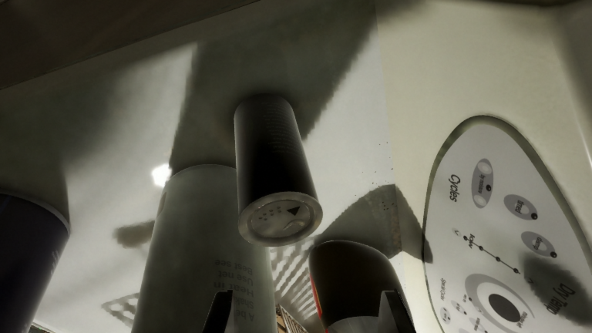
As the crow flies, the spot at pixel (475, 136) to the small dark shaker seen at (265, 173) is 117 mm.
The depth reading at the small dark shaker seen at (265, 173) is 159 mm.
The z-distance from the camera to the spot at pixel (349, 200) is 296 mm.
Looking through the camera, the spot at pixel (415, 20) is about 170 mm away.
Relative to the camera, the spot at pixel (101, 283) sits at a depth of 330 mm.
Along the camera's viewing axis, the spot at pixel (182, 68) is 197 mm out.
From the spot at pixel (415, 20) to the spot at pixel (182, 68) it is 133 mm.
